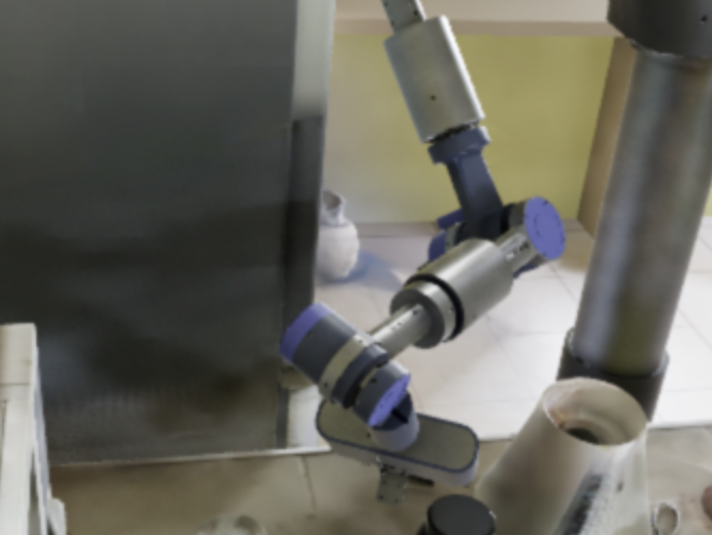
How far from the camera would you say the point at <140, 429> is, in cm? Roughly is fine. Don't use digits.

one hundred twenty-four centimetres

How much more distant than the point at <443, 454> is the point at <67, 375>, in cm? Roughly is fine. Don't use digits.

twenty centimetres

From the camera, how far is the point at <13, 225>, in cm? Roughly is fine. Don't use digits.

one hundred eight centimetres

From the viewpoint of this shot, is the point at <477, 163> under 60 centimetres away?

no

In terms of depth, which comes first from the camera: the point at <370, 349> or the point at <221, 347>?

the point at <370, 349>

How far apart are the point at <140, 429> and the point at <67, 375> in real space, point to point, in cm? Roughly is fine. Don't use digits.

twelve centimetres

